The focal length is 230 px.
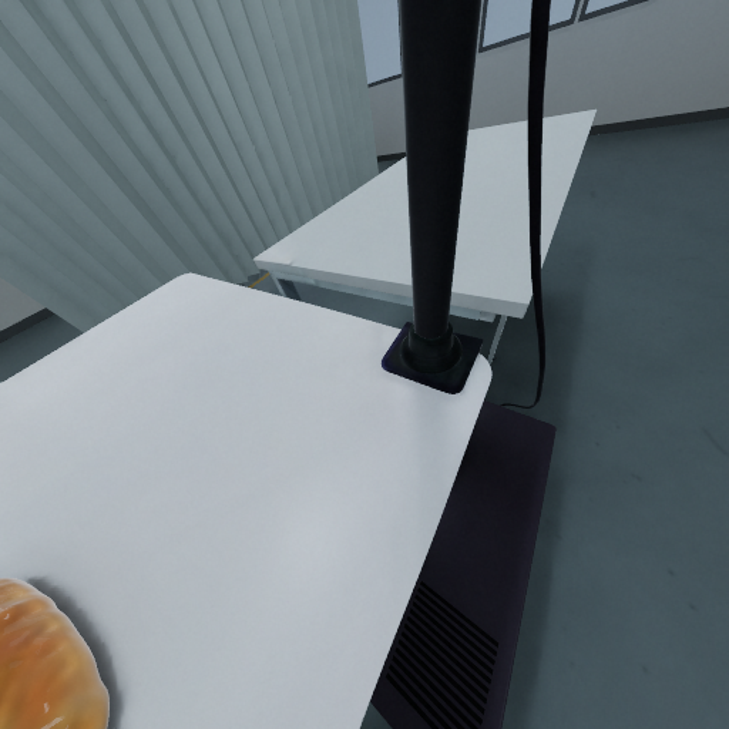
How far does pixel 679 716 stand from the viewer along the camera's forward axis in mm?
486

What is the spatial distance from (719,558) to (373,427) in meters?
1.126

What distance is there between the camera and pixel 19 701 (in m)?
0.103

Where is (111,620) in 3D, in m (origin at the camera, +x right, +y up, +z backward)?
(-0.150, -0.152, -0.136)

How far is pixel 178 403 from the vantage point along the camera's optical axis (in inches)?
9.45

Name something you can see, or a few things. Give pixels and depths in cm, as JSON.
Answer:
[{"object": "black stand", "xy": [427, 368], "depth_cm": 19.2}]

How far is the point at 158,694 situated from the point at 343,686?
0.311 feet

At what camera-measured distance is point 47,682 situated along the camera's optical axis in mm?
108

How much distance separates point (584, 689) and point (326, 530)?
0.917m

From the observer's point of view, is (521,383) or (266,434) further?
(521,383)

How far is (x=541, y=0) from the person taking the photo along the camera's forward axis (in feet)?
0.252

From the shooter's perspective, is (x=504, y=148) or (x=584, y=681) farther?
(x=504, y=148)

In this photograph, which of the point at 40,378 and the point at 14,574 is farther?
the point at 40,378

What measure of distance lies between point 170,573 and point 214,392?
144 millimetres

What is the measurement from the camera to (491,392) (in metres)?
1.028

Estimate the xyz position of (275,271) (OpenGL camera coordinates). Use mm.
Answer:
(-218, 228, -562)

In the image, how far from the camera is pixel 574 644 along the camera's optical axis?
0.569m

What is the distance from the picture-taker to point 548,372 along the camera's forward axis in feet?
3.393
